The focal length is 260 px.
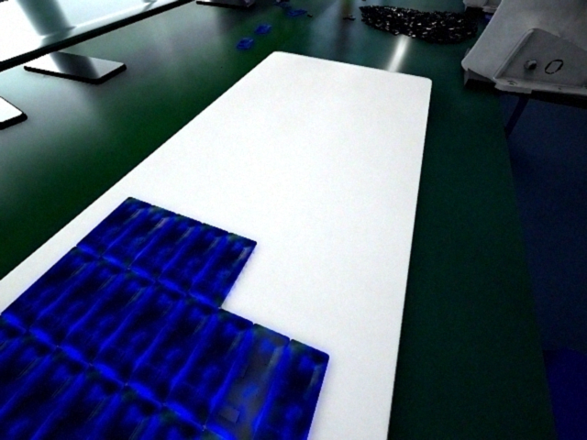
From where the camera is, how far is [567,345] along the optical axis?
850mm

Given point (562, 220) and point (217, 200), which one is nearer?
point (217, 200)

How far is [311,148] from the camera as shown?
326mm

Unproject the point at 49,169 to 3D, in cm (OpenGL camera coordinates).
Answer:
(-30.8, 6.4, -32.5)

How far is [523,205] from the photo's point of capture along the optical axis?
4.054 feet

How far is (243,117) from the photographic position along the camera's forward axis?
0.366 metres

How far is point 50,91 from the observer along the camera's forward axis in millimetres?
447

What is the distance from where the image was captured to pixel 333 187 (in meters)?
0.284

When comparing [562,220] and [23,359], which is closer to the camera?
[23,359]

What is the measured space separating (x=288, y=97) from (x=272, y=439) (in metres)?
0.410

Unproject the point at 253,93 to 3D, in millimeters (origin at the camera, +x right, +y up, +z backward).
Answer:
(-64, 201, -410)

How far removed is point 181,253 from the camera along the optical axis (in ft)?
0.735

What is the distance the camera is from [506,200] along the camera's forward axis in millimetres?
307

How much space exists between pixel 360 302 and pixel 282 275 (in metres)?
0.066

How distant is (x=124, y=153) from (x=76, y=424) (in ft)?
1.001

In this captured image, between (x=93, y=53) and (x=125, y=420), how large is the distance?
0.702 meters

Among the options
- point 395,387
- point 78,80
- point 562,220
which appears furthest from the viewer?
point 562,220
